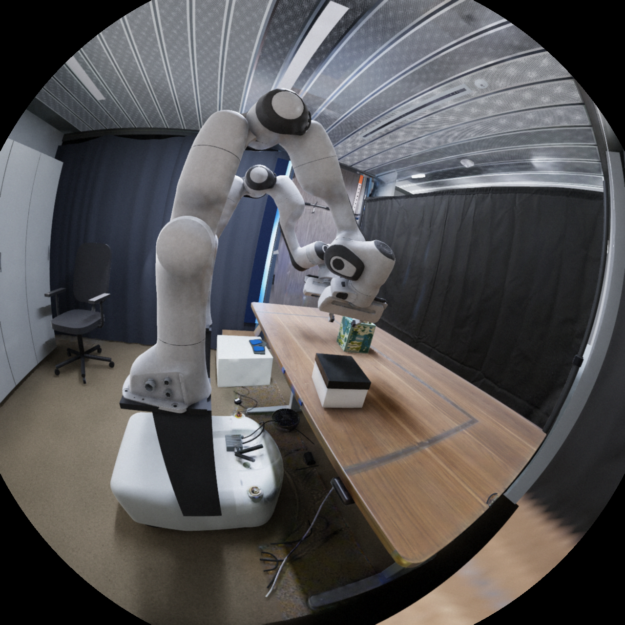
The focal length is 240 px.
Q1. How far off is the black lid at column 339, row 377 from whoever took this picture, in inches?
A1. 22.8

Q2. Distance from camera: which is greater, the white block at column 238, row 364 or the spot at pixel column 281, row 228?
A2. white block at column 238, row 364

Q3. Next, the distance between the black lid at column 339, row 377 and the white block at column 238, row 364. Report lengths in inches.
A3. 62.4

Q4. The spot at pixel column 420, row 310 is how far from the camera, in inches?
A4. 45.2

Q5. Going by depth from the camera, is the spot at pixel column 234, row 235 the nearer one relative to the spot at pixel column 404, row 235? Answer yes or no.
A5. No.

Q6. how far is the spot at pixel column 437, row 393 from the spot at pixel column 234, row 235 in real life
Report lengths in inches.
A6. 90.9

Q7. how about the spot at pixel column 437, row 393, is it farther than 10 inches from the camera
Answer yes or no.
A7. Yes.

